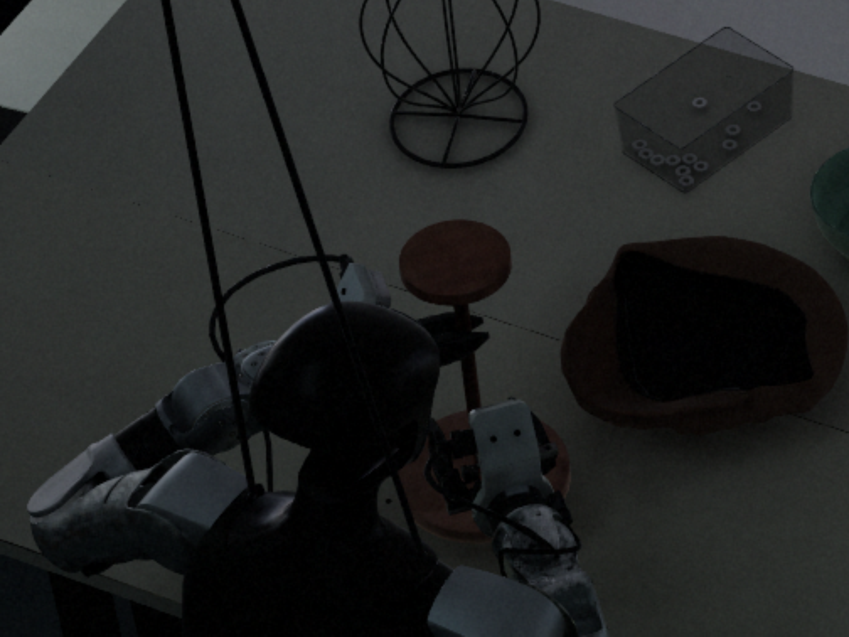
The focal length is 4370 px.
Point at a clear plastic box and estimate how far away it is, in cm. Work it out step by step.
Pixel: (716, 76)
Endpoints: (633, 160), (779, 57)
Size in the image = √((779 - 633)² + (160 - 57)²) = 179 px
True size ≈ 16.3 cm
Distance from the camera = focal length × true size / size in the image = 4370 × 16.3 / 179 = 397.9 cm
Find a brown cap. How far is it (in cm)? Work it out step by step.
Pixel: (686, 305)
Endpoints: (564, 336), (848, 336)
Size in the image = 848 - 564 = 284 px
True size ≈ 24.0 cm
Distance from the camera = focal length × true size / size in the image = 4370 × 24.0 / 284 = 369.3 cm
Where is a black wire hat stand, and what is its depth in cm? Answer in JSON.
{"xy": [452, 71], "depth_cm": 403.0}
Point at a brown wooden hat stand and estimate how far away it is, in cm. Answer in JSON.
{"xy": [455, 253], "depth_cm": 346.6}
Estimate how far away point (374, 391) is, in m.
3.107
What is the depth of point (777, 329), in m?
3.786
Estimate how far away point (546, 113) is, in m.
4.032
